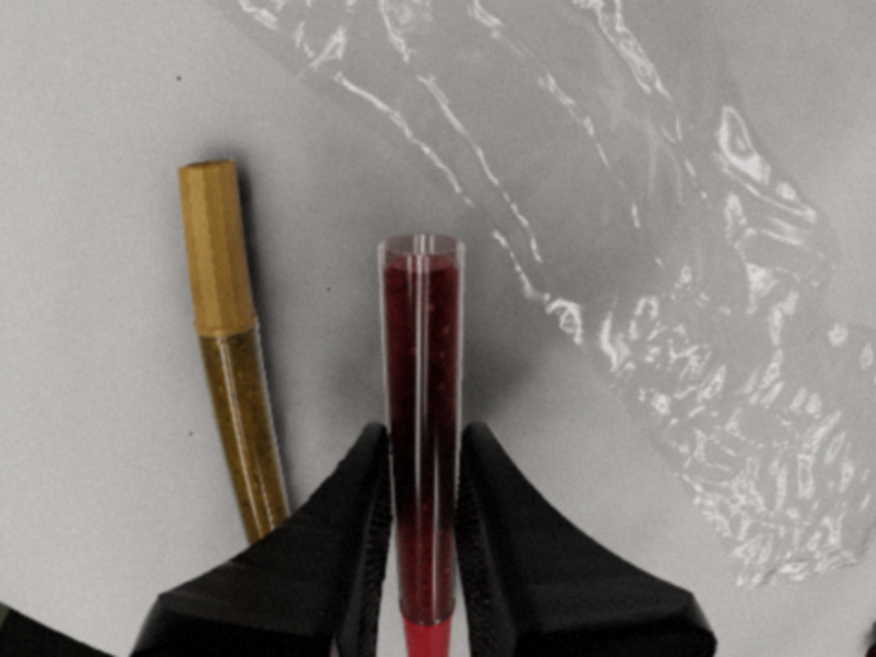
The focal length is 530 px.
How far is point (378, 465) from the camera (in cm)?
9.3
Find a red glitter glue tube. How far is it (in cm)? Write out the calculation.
Location: (417, 460)
Edges: (387, 429), (459, 429)
Size in the image = 459 − 387 = 72 px
Real size ≈ 1.4 cm
Distance from the camera = focal length × real size / size in the image = 530 × 1.4 / 72 = 10.3 cm
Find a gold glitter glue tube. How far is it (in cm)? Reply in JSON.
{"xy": [253, 418], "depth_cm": 12.0}
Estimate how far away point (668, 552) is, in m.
0.17
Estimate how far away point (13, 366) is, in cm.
12.6
